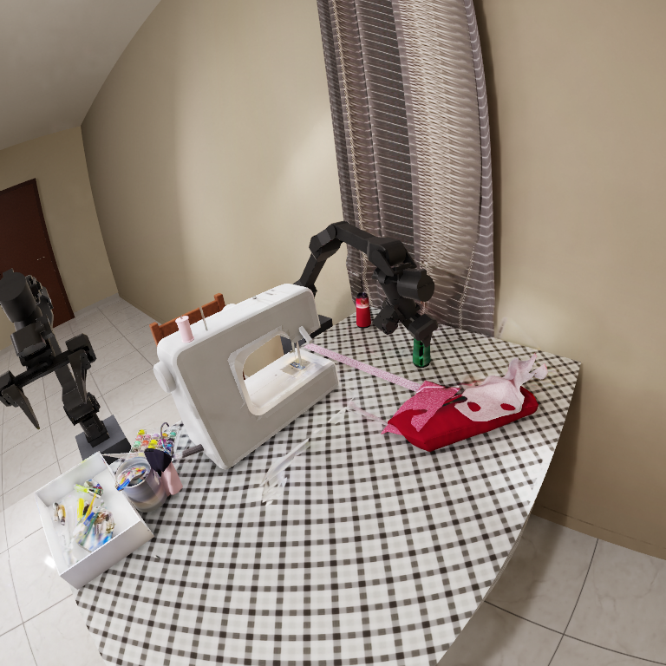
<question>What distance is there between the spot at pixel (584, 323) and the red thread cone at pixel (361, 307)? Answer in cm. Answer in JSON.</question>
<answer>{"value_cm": 68.8}</answer>
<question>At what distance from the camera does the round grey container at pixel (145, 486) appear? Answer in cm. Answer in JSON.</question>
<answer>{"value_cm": 53.6}</answer>
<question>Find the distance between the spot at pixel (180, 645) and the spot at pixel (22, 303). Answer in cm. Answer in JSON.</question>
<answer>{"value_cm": 55.8}</answer>
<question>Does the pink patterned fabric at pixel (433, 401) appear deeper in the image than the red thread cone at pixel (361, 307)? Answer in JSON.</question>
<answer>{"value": false}</answer>
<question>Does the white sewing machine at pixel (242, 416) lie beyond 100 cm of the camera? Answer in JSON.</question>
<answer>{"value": false}</answer>
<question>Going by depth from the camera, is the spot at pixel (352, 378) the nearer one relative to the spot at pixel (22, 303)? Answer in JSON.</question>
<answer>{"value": false}</answer>
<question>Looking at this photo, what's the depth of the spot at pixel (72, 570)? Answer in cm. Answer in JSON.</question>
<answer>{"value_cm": 37.3}</answer>
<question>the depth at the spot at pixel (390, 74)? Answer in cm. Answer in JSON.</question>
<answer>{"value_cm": 77.9}</answer>
